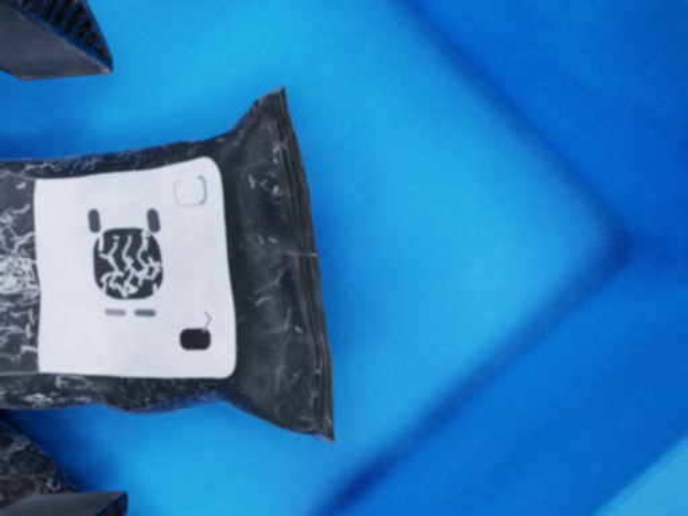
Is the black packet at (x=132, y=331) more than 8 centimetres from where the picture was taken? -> Yes
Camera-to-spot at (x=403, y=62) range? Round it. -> 20 centimetres
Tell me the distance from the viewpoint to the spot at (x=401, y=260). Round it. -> 20 centimetres
